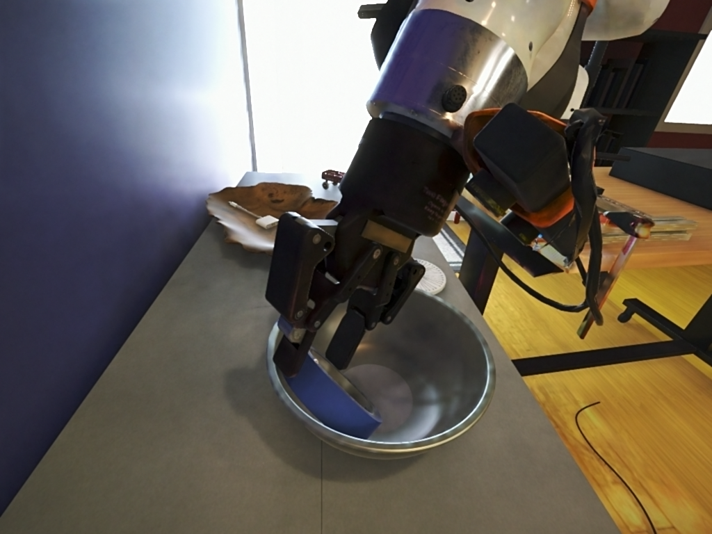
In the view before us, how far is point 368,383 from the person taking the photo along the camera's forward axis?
0.339 metres

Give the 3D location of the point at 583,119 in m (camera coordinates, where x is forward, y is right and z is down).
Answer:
(0.113, 0.080, -0.052)

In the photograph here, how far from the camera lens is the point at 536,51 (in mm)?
189

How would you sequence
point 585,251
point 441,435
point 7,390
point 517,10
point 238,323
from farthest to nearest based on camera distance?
point 585,251 → point 238,323 → point 7,390 → point 441,435 → point 517,10

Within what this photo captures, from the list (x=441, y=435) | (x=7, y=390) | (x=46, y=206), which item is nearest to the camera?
(x=441, y=435)

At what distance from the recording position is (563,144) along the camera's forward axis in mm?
109

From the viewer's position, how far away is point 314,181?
2.998 ft

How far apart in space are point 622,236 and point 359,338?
24.68 inches

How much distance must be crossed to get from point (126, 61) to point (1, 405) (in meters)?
0.383

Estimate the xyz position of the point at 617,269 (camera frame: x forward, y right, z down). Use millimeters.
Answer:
(566, 457, 4)

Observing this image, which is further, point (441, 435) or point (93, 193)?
point (93, 193)

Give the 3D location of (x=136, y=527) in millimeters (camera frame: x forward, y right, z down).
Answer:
(226, -153, 182)

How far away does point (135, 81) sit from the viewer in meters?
0.411

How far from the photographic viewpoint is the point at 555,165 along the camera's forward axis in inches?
4.62

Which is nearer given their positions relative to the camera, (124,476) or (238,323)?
(124,476)

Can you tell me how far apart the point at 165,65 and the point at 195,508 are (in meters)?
0.581

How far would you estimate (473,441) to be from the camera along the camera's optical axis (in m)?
0.294

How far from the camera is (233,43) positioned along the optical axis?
941 millimetres

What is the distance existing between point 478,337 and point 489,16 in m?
0.239

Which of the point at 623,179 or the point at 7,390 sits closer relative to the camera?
the point at 7,390

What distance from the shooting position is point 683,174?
0.868m

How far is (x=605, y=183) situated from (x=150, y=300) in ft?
3.994

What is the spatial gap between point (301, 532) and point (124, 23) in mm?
558
